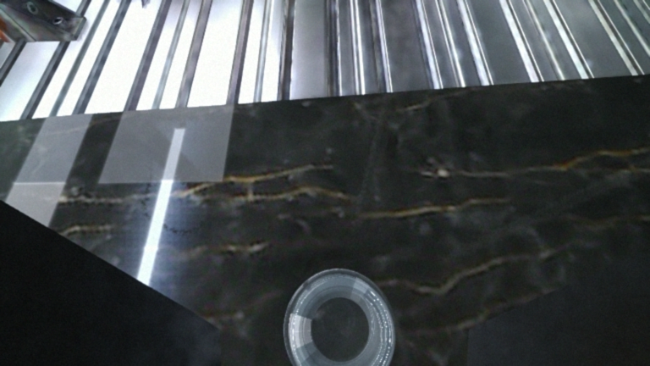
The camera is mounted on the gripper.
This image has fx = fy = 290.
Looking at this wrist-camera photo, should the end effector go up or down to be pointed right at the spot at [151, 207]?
Up.
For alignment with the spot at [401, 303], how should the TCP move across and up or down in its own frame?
1.5 inches right; 1.3 inches down.
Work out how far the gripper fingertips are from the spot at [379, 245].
4.1 inches.
